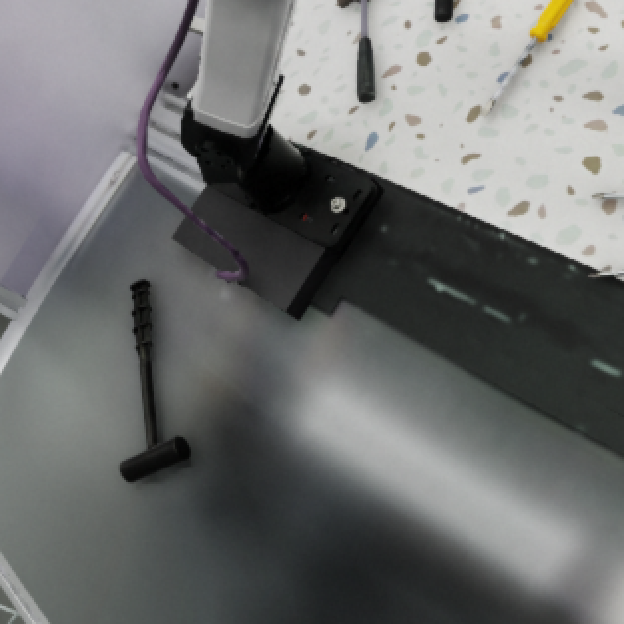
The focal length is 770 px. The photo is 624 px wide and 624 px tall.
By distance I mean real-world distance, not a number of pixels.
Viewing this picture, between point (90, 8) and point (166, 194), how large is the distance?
0.403 m

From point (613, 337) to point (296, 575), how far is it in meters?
0.300

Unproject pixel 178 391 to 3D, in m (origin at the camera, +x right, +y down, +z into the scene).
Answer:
(-0.125, 0.074, 0.707)

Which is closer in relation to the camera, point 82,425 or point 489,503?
point 489,503

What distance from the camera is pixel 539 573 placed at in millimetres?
476

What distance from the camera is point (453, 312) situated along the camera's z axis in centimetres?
58.6

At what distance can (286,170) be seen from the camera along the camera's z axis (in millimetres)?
659

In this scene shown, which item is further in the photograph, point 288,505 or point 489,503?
point 288,505

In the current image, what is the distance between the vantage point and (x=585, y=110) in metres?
0.590

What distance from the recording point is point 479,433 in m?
0.536

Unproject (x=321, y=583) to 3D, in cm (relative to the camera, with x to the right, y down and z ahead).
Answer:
(0.2, 20.5, 55.9)

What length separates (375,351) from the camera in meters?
0.609

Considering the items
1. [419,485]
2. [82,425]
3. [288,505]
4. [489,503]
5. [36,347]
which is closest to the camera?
[489,503]

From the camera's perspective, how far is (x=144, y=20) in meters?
0.846

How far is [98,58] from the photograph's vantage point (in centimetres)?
83.1

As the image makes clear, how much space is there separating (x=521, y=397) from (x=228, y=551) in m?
0.273

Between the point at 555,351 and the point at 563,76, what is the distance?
0.830ft
